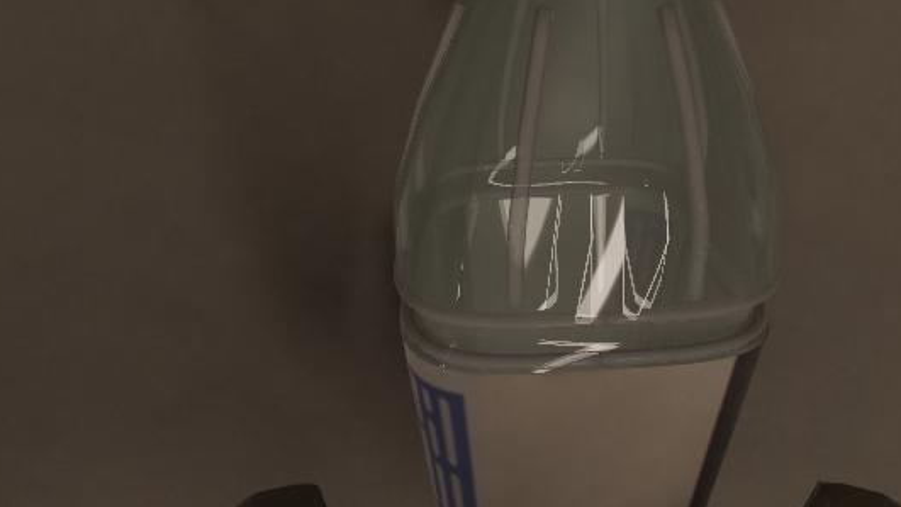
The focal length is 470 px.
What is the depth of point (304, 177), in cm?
10.8
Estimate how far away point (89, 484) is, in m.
0.161
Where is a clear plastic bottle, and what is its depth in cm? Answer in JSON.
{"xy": [576, 43], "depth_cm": 5.1}
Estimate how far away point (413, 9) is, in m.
0.091
